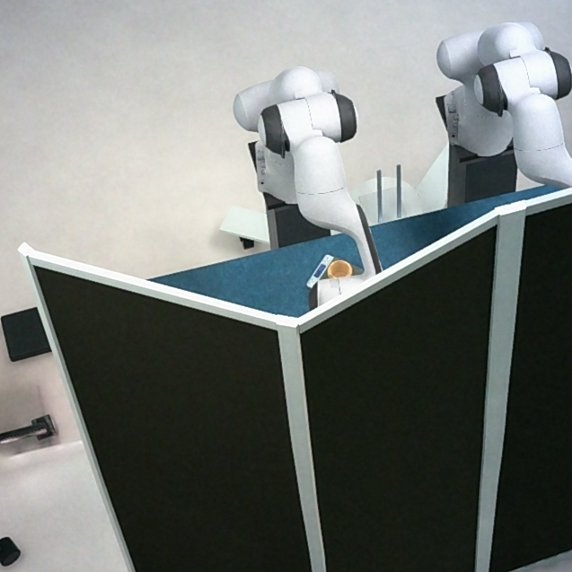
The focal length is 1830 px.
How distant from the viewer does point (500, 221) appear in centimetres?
333.3

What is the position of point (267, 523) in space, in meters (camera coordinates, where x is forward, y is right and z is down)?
(4.022, -0.041, 0.520)

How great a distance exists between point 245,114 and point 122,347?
3.083ft

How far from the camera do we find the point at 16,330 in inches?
207.12

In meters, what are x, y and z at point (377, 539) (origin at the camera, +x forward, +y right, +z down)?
(4.184, 0.209, 0.578)

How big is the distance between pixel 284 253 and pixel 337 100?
24.71 inches

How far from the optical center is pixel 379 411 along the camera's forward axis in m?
3.68

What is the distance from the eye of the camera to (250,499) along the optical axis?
12.941 ft

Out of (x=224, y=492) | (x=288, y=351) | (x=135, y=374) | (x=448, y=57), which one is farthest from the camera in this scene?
(x=448, y=57)

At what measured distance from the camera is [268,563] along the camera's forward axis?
4.22 metres

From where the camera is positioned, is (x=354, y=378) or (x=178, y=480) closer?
(x=354, y=378)

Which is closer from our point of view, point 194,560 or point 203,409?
point 203,409

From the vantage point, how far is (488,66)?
404.4cm

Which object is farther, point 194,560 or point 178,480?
point 194,560

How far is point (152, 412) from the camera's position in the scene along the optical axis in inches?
147.01

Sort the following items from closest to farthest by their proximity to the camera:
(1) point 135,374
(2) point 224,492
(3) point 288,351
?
1. (3) point 288,351
2. (1) point 135,374
3. (2) point 224,492

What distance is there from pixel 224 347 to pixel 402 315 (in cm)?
33.9

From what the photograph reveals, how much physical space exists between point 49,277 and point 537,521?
1699 mm

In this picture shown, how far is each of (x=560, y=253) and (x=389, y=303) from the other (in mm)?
381

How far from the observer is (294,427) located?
3.56 meters

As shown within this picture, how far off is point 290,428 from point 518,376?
1.921 ft

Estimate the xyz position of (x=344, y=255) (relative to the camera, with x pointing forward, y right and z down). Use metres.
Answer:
(4.503, 0.143, -0.075)

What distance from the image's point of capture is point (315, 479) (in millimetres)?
3753
